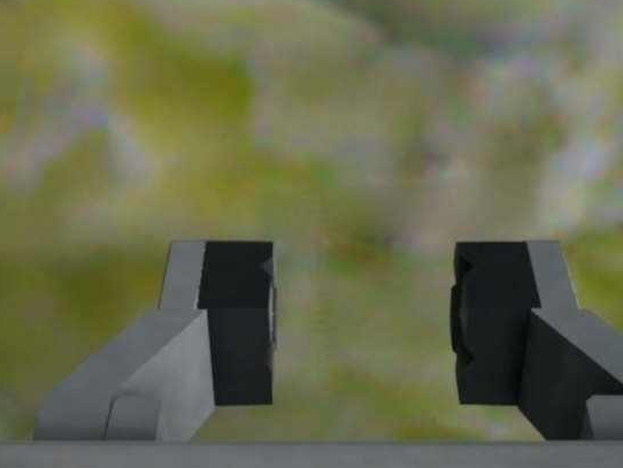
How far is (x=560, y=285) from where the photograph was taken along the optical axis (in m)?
0.150

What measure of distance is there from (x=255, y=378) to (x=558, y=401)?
40mm

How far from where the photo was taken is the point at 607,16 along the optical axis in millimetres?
200

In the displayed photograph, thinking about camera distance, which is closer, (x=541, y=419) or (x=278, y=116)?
(x=541, y=419)

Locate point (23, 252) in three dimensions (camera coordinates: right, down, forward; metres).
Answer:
(-0.059, 0.004, 0.235)

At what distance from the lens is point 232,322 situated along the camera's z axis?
0.149 meters

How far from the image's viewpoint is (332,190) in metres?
0.224

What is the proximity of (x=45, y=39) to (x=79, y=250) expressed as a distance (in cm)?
4.8

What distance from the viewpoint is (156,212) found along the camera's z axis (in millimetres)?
228

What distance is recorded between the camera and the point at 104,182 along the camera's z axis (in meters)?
0.224

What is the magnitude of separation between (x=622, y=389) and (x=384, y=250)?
102 mm

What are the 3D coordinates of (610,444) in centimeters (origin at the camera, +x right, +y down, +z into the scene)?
(3.1, 2.2, 11.7)

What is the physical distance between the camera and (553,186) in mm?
222

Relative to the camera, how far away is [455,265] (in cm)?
16.1

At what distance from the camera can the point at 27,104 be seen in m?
0.213

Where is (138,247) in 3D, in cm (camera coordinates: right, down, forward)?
(-3.5, 0.3, 23.3)

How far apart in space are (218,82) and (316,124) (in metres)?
0.020

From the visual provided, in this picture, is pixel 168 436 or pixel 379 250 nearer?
pixel 168 436

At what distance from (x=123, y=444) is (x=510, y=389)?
0.197 ft

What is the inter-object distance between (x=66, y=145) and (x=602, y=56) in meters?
0.102
